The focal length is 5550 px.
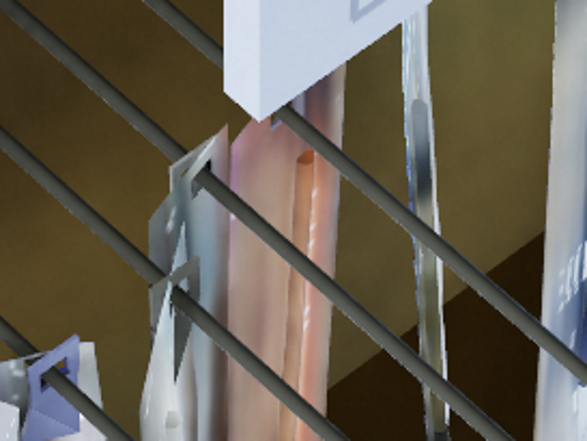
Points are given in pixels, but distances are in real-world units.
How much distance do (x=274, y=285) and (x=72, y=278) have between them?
12.64 inches

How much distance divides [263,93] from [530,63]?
0.701 metres

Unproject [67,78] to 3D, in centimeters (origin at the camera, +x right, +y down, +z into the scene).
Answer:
(-7.1, -4.4, 173.6)

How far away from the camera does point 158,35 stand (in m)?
1.759

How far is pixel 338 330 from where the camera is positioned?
1976 mm

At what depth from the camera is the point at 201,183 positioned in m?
1.434

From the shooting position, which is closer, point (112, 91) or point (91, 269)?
point (112, 91)

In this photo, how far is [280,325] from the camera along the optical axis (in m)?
1.521

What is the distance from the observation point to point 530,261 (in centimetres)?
203.2

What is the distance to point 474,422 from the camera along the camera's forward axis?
4.551 ft

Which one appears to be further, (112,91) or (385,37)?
(385,37)

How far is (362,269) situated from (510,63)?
0.091 meters

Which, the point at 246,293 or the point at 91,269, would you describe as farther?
the point at 91,269

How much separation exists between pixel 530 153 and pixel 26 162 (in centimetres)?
58.1

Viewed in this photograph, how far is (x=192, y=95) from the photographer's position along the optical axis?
179.8 centimetres

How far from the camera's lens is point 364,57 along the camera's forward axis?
1.864 m

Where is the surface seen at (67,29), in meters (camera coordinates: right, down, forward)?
(-0.070, -0.059, 1.718)
